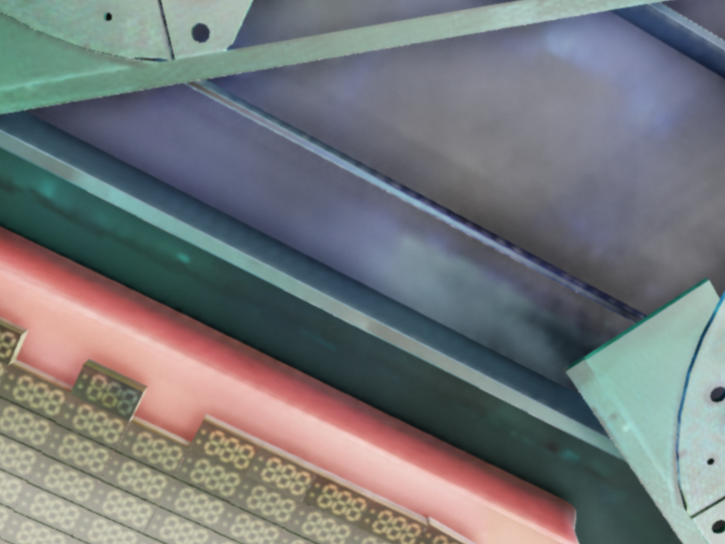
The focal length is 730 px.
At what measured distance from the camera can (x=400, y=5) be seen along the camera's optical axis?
0.207 m

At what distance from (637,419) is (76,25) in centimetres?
17.1

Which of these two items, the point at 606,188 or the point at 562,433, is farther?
the point at 562,433

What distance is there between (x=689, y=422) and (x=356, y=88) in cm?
12.9

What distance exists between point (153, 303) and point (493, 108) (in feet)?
0.395

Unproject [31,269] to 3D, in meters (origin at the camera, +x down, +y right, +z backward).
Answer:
(-0.001, -0.098, -0.216)

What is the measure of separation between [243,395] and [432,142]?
94mm

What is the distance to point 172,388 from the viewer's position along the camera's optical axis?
21.6 centimetres

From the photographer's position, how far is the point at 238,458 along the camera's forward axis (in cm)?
21.6

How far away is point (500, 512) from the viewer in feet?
0.739

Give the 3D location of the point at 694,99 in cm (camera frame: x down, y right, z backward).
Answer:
(-5.1, 9.8, -21.3)

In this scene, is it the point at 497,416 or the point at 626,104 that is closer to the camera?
the point at 626,104

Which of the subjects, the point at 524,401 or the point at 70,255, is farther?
the point at 70,255

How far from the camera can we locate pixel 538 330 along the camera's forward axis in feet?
0.757

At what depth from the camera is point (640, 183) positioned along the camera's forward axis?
0.719ft

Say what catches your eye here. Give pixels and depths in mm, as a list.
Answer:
- small rectangular component (283, 471): 217 mm

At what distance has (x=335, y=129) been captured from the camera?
21.5 centimetres

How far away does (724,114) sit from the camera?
0.214 m
